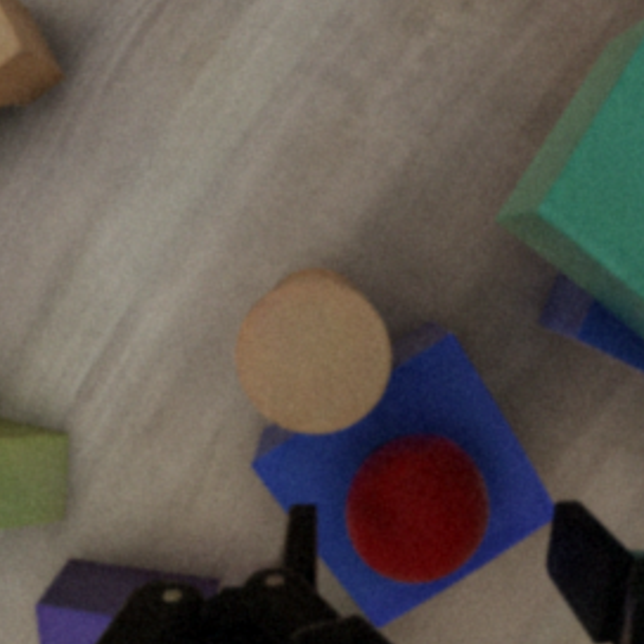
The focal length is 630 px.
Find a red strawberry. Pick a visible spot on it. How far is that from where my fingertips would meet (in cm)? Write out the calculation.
Where the fingertips would meet: at (434, 527), depth ≈ 16.6 cm
Red strawberry: at (396, 500), depth ≈ 16.6 cm
Forward = object depth − fingertip depth = 16.6 − 16.6 = 0.0 cm
Right of the fingertips ≈ -1.0 cm
Down from the fingertips ≈ -0.7 cm
Straight-line distance = √(forward² + right² + down²) = √(0.0² + (-1.0)² + (-0.7)²) = 1.2 cm
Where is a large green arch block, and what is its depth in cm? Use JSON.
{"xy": [642, 249], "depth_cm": 14.5}
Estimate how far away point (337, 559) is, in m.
0.206
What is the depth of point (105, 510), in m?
0.241
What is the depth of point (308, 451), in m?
0.196
